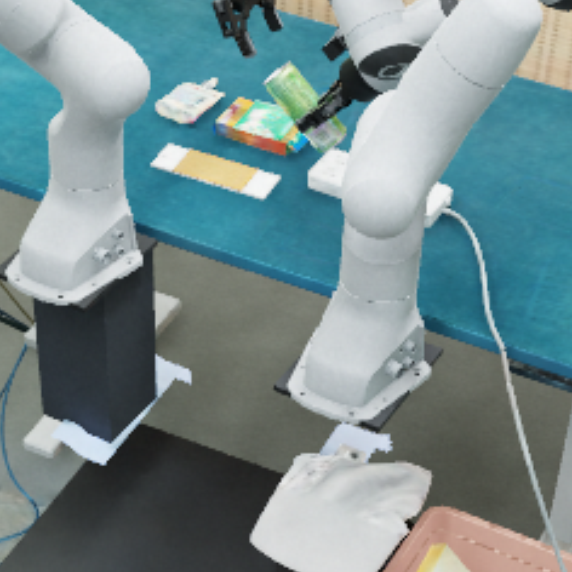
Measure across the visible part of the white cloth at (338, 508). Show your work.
Actual size ~ 22.3 cm
Edge pixels: (281, 480), (400, 540)
Size in the image = sqrt((400 - 281)**2 + (540 - 480)**2) = 133 px
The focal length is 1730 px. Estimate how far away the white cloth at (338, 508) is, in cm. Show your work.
Depth = focal length * actual size / size in the image = 1730 * 22.3 / 133 = 290.1 cm
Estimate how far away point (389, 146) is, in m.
2.21
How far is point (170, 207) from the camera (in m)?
2.80
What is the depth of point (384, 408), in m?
2.45
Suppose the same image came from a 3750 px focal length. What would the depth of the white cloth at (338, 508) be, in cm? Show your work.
Depth = focal length * actual size / size in the image = 3750 * 22.3 / 133 = 628.8 cm
